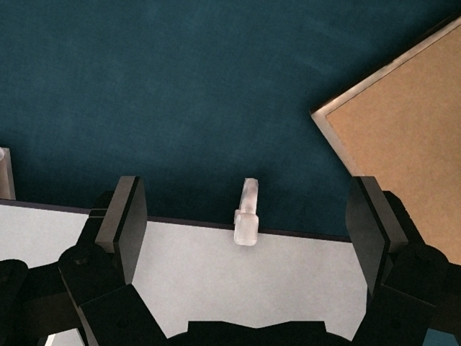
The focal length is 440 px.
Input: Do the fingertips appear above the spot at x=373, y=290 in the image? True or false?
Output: true
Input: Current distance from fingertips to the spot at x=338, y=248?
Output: about 0.094 m
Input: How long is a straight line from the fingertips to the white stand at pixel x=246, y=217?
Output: about 0.062 m
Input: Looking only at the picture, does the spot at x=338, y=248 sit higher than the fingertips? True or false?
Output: false
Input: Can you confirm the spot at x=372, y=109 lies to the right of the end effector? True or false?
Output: true
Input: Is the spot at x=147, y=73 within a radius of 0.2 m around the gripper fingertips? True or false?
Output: true
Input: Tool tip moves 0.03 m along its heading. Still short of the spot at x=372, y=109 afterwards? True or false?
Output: true
